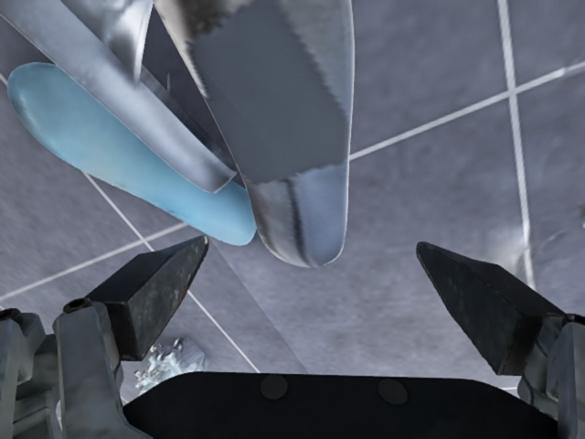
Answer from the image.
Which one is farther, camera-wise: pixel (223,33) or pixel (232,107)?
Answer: pixel (232,107)
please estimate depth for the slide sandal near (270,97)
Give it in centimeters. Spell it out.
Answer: sixteen centimetres
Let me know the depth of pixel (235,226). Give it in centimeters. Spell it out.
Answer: thirty centimetres
